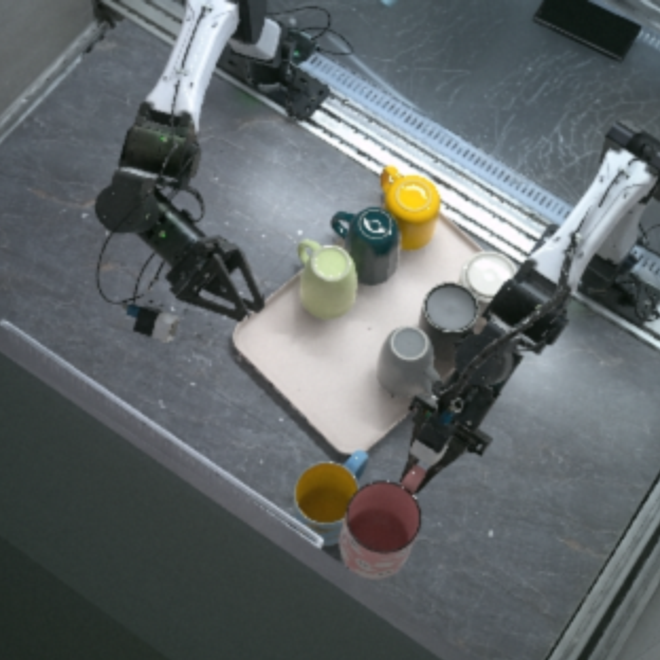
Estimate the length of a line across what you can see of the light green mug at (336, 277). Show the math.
Physical size: about 8.1 cm
Endpoints: (300, 280), (357, 276)
Apparent size = sqrt((357 - 300)^2 + (280 - 276)^2) = 57 px
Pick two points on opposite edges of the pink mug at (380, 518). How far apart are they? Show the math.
Physical size: about 8.8 cm
Endpoints: (347, 510), (419, 528)
Apparent size = sqrt((419 - 347)^2 + (528 - 510)^2) = 74 px
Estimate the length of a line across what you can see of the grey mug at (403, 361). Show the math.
Physical size: about 8.0 cm
Endpoints: (377, 361), (433, 361)
Apparent size = 433 - 377 = 56 px
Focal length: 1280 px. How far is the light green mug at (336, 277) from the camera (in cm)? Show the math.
Distance from the camera = focal length * physical size / apparent size = 1280 * 8.1 / 57 = 181.9 cm
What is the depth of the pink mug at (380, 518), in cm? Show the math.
Distance from the camera = focal length * physical size / apparent size = 1280 * 8.8 / 74 = 152.2 cm
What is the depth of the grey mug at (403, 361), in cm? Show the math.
Distance from the camera = focal length * physical size / apparent size = 1280 * 8.0 / 56 = 182.9 cm
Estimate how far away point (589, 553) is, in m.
1.76
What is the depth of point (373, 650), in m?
0.86
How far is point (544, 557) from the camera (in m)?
1.75
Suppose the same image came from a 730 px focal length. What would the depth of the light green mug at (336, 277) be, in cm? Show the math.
Distance from the camera = focal length * physical size / apparent size = 730 * 8.1 / 57 = 103.7 cm
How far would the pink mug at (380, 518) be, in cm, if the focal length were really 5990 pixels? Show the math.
Distance from the camera = focal length * physical size / apparent size = 5990 * 8.8 / 74 = 712.3 cm
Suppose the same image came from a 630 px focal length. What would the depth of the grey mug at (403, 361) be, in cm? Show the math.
Distance from the camera = focal length * physical size / apparent size = 630 * 8.0 / 56 = 90.0 cm
